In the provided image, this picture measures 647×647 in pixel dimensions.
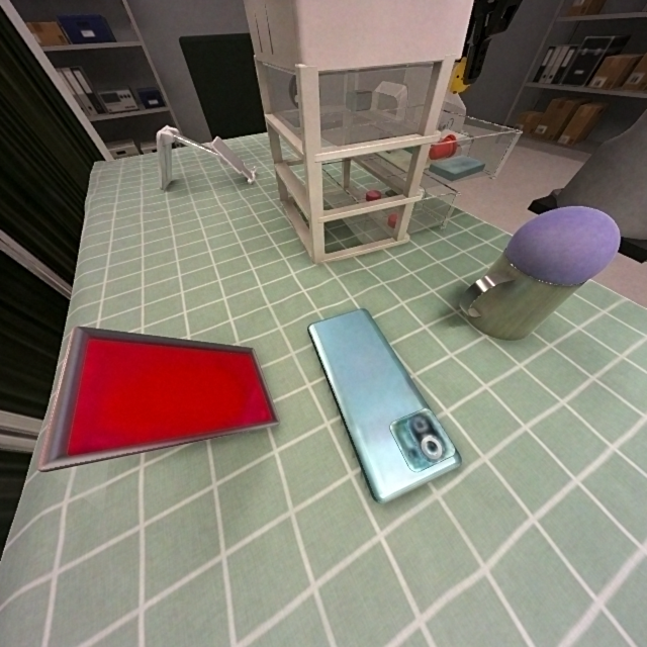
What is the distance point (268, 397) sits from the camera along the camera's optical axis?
197 millimetres

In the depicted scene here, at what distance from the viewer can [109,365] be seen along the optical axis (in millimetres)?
133

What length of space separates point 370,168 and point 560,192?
1.096ft

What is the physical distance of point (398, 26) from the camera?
168 mm

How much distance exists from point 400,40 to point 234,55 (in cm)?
183.9

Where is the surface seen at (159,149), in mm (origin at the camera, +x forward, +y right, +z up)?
(433, -324, 343)

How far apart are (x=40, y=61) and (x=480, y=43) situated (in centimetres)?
130.5

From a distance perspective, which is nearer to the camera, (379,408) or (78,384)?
(78,384)

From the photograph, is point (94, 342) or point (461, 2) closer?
point (94, 342)

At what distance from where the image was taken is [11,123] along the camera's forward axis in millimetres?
619

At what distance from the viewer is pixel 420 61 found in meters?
0.19

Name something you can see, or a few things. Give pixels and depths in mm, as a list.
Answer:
- white drawer organizer [345, 51]: 168 mm
- purple ball [543, 248]: 166 mm
- smartphone [399, 453]: 163 mm
- red box [135, 391]: 132 mm
- metal cup [519, 309]: 200 mm

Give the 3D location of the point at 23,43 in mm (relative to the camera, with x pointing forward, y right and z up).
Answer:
(683, -932, 869)

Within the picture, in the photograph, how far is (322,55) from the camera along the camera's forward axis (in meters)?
0.17

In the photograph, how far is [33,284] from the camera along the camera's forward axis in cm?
60.4

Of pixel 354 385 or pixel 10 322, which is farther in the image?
pixel 10 322

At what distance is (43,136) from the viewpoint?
0.70m

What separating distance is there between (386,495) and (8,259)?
39.06 inches
